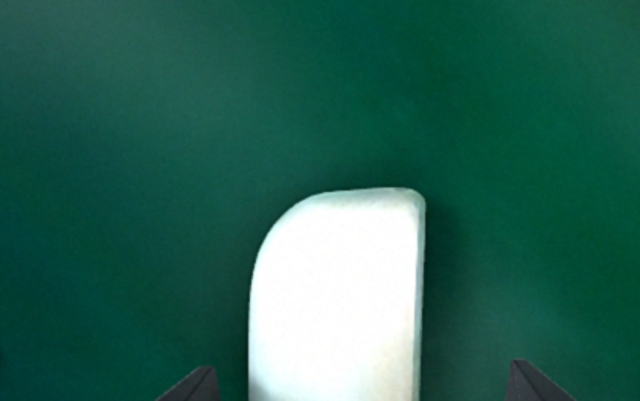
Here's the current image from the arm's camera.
Input: Please determine whether the point at (396,269) is closer to the camera than the point at (0,98). Reply YES or NO.
Output: YES
Input: For this image, determine the depth of the point at (503,81).
Output: 127 millimetres
Input: Report the point-to-point distance between the point at (127,302) and the point at (396,269).
Output: 78 millimetres
Input: At what distance from the camera does the point at (127,302) appear?
Output: 142 millimetres
Input: Is the point at (476,337) less than 200 millimetres out from the lens? Reply YES or NO.
Output: YES
Input: From where this photo was taken, how far away is the point at (416,182)?
Output: 132 millimetres
Input: Between the point at (503,81) and the point at (476,337), what's the distance?
Output: 65 millimetres
